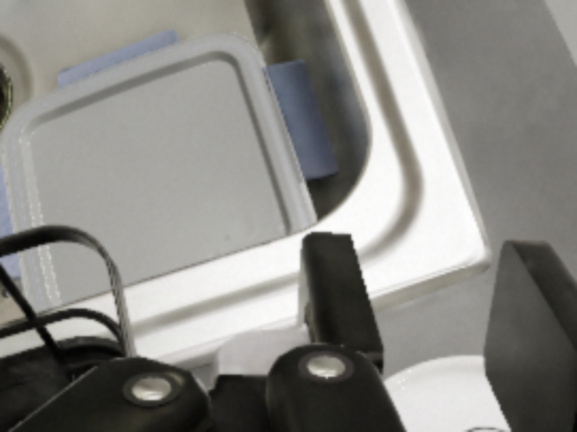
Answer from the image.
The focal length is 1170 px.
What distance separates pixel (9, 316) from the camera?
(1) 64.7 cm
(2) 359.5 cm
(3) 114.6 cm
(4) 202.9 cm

1

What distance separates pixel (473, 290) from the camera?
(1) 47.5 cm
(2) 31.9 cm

1

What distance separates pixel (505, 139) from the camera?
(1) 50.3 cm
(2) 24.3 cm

1

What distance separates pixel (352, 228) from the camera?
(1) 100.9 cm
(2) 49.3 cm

2

